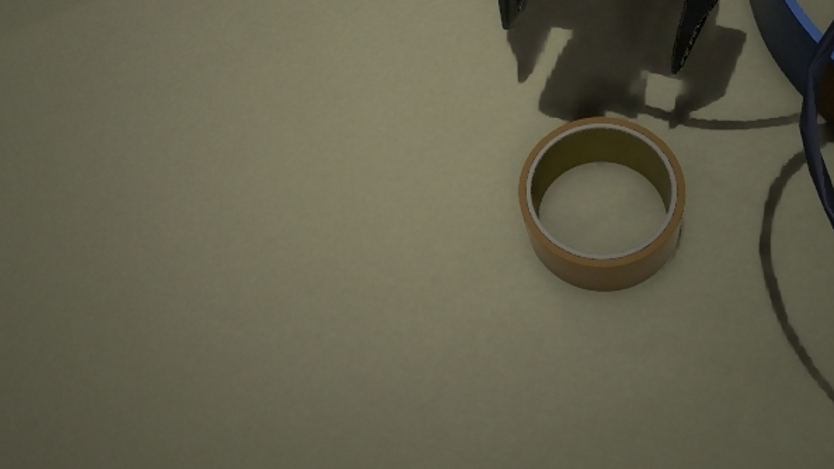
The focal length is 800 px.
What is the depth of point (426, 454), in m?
0.449
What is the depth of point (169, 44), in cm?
62.9
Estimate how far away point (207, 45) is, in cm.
61.9
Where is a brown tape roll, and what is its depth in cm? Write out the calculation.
Pixel: (664, 172)
Edge pixels: (601, 116), (601, 291)
Size in the image = 291 - 116 = 175 px
Real size ≈ 10.1 cm
Distance from the camera = focal length × real size / size in the image = 800 × 10.1 / 175 = 46.2 cm
